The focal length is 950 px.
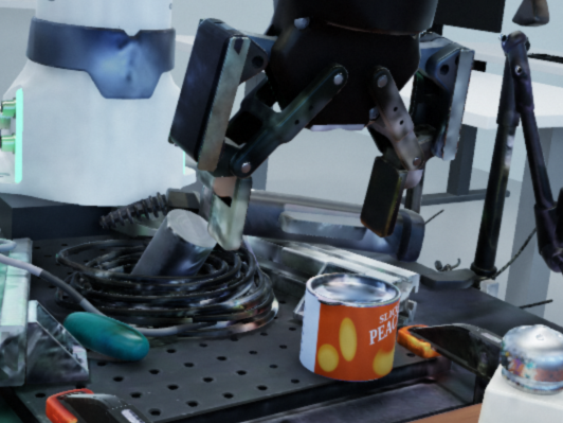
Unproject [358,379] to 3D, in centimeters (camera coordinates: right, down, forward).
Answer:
(5.1, 11.0, 63.0)

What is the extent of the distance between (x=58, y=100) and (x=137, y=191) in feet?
0.312

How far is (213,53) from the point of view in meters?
0.400

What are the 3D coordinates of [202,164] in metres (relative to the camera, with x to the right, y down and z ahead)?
(-0.034, -0.020, 0.410)

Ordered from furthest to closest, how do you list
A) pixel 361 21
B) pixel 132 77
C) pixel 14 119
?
pixel 14 119, pixel 132 77, pixel 361 21

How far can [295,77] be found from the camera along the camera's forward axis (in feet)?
1.381

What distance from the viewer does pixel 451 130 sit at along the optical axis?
47.9cm

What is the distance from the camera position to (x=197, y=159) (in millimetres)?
411

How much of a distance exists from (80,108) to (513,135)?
15.43 inches

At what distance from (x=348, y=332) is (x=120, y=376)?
149 millimetres

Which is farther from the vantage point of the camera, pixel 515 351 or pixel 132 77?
pixel 132 77

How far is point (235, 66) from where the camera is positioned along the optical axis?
15.65 inches

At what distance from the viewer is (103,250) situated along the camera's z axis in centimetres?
87.1

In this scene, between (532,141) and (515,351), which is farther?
(532,141)

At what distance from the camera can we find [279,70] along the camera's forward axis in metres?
0.417

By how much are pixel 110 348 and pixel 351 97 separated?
275mm

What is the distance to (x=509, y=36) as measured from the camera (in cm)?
82.7
